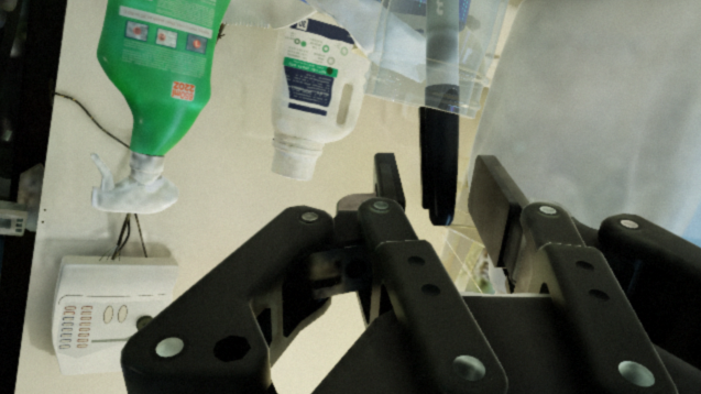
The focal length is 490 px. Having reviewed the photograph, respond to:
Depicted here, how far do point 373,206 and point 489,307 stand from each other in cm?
4.0

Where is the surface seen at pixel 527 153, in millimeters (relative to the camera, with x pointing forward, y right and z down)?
(323, 118, -29)

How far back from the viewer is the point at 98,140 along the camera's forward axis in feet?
2.556

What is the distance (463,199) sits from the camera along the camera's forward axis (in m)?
1.227

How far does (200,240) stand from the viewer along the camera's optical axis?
91.4 centimetres

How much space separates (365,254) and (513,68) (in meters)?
0.271

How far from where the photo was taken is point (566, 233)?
0.115 m

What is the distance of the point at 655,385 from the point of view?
0.071m

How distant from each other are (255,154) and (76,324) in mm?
413

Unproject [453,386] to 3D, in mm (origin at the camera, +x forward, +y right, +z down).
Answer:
(69, 15, 27)

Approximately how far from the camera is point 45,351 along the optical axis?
0.835m

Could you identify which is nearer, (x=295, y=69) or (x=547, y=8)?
(x=547, y=8)

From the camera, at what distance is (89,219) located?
31.78 inches

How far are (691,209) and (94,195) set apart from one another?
0.485 m

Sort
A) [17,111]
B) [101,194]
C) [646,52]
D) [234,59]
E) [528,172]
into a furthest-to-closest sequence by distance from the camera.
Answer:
[17,111], [234,59], [101,194], [528,172], [646,52]

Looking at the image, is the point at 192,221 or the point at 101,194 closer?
the point at 101,194

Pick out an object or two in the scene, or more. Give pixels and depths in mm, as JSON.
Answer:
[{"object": "marker", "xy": [446, 155], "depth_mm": 165}, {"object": "clear container", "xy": [450, 7], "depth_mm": 155}]

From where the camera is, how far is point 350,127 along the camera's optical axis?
691 mm
